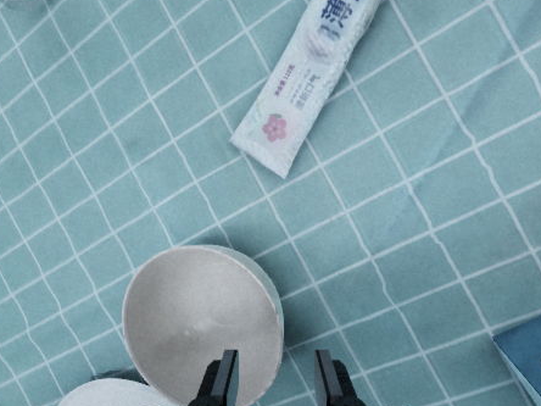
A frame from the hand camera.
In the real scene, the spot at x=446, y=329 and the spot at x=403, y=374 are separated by 1.9 inches, point to point.
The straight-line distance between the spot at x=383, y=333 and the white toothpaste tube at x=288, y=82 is 7.7 inches.
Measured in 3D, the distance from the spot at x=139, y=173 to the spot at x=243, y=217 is 3.9 inches.
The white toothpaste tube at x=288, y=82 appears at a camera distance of 9.2 inches.
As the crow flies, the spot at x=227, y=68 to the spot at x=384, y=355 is 9.8 inches.
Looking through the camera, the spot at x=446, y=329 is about 9.3 inches away.
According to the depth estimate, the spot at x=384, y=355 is 9.8 inches from the camera.
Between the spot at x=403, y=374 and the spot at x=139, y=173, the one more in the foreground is the spot at x=403, y=374.
